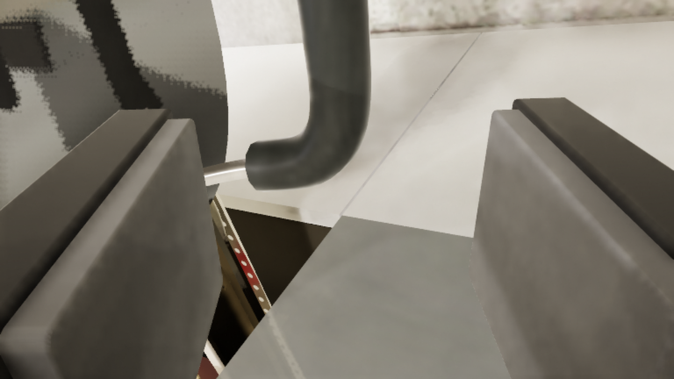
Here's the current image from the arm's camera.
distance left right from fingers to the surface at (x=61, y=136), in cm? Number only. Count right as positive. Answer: -5.5
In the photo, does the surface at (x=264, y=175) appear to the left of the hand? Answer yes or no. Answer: Yes.
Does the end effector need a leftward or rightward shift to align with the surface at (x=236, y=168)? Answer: left
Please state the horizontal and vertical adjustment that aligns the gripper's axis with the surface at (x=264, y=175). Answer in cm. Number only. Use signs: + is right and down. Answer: (-1.7, 1.8)
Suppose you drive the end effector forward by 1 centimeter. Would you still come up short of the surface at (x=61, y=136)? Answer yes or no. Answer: Yes.
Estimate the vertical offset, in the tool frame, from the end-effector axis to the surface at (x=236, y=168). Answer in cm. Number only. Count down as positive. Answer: 2.0
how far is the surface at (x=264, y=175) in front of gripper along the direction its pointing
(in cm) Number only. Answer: 4.2
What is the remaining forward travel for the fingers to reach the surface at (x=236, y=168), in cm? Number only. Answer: 5.0
